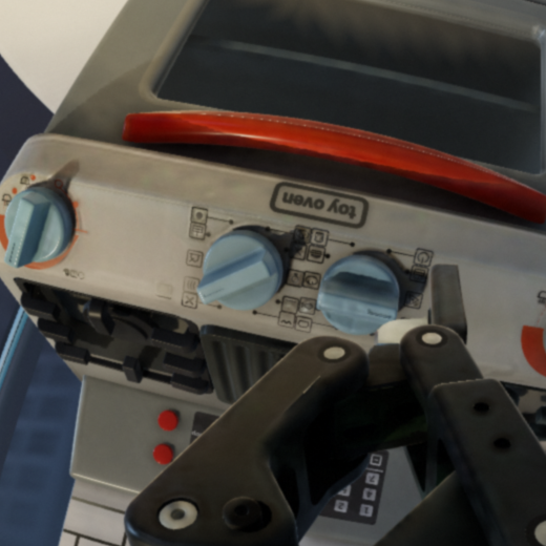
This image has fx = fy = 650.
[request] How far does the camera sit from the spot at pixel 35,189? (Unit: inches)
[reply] 13.2 inches
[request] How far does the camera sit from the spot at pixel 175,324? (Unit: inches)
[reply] 16.9 inches
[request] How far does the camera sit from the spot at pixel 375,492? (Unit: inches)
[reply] 18.9 inches
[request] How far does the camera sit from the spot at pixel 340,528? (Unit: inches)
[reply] 18.9 inches
